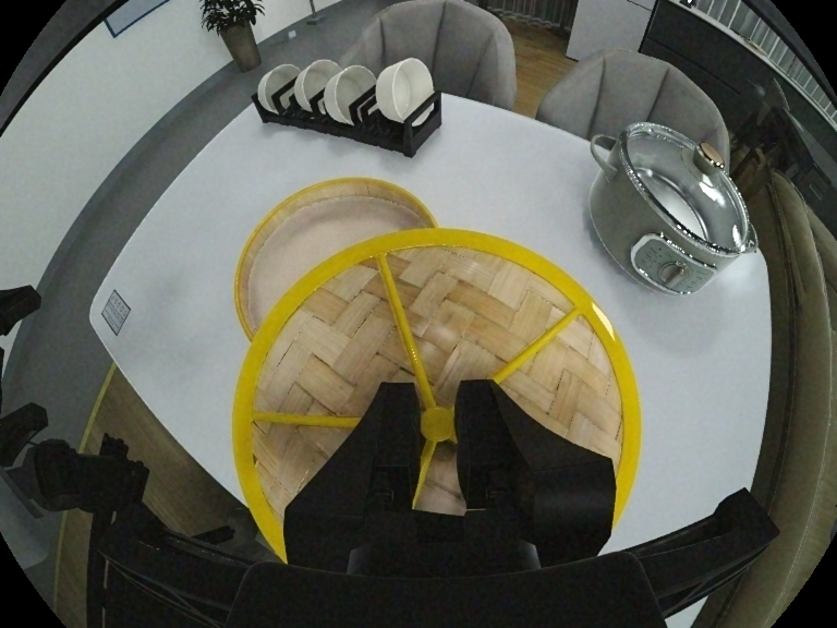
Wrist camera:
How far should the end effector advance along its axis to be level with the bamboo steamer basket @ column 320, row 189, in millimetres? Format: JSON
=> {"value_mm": 255}
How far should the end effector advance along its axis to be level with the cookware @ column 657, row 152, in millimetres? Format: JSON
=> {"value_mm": 251}
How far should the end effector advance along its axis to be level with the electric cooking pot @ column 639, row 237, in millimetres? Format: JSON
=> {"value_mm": 245}
